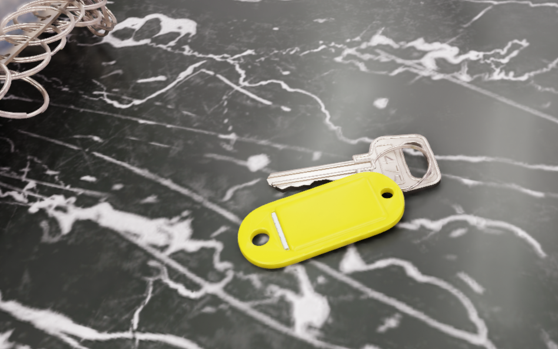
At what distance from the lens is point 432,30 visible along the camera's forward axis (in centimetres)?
22.9

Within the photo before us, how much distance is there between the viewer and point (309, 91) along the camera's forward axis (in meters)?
0.21

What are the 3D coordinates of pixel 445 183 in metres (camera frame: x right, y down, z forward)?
(0.050, 0.003, 0.177)

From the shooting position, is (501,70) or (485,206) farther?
(501,70)

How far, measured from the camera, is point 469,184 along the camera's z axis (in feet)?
0.58

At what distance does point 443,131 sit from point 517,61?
1.82 inches

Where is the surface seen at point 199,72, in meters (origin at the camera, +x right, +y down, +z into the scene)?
(-0.031, -0.040, 0.229)

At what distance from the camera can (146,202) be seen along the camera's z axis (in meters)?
0.19

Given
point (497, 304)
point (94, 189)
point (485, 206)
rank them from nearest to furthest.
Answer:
point (497, 304) → point (485, 206) → point (94, 189)

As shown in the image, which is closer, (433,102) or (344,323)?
(344,323)

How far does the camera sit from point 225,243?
172 mm

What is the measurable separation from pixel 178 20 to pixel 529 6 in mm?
145

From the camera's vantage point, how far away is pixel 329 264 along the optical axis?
0.533 feet

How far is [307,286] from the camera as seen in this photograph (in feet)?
0.52

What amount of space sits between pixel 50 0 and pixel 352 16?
0.380 feet

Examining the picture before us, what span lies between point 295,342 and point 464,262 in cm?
5.0

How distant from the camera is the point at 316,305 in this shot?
0.508 feet

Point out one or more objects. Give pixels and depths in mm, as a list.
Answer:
- ring-edged oval disc [45,0]: 204 mm
